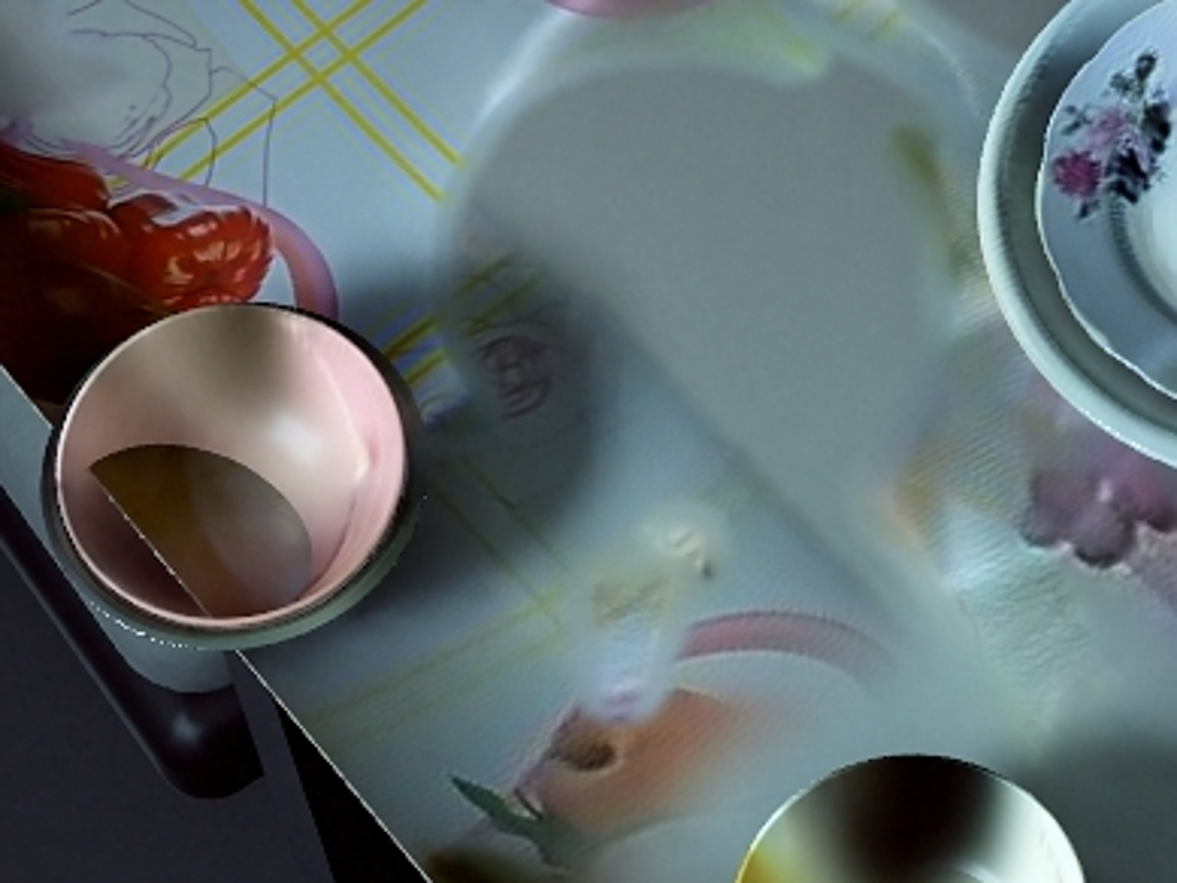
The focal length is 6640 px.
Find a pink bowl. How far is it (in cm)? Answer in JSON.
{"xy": [331, 427], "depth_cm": 211.1}
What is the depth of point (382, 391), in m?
2.08
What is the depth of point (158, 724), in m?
2.86
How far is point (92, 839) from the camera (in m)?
2.96
